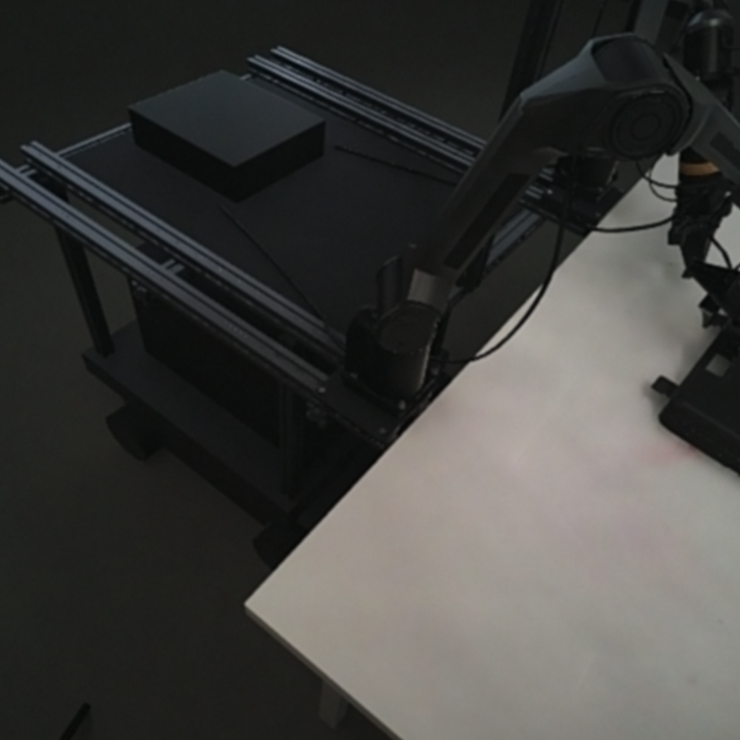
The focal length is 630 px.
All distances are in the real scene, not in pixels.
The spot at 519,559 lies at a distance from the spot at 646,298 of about 51.1 cm.
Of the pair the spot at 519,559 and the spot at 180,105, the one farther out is the spot at 180,105.
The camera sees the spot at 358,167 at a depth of 119.2 cm.
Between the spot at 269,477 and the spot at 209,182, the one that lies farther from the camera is the spot at 269,477.
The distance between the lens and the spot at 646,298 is 97.4 cm.
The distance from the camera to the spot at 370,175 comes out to 117.7 cm.
